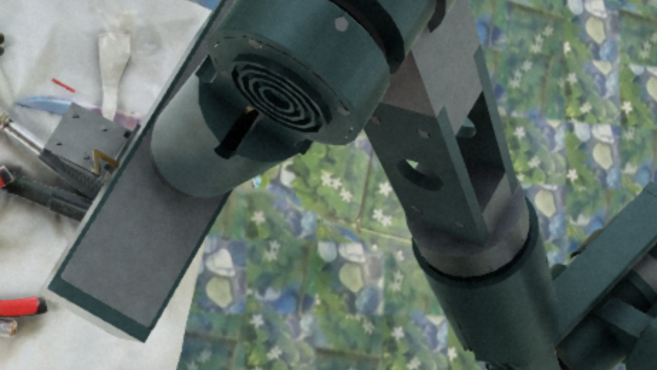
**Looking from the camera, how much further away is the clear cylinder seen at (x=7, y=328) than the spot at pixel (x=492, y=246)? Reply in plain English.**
Around 0.334 meters deeper.

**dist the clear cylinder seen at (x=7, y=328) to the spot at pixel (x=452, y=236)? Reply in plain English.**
Around 0.460 meters, point to point.

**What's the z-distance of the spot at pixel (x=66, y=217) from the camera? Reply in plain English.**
The depth is 0.692 meters.

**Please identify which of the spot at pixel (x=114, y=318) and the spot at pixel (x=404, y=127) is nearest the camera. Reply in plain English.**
The spot at pixel (x=404, y=127), I think.

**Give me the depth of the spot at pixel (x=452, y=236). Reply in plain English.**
Roughly 0.334 meters from the viewpoint.

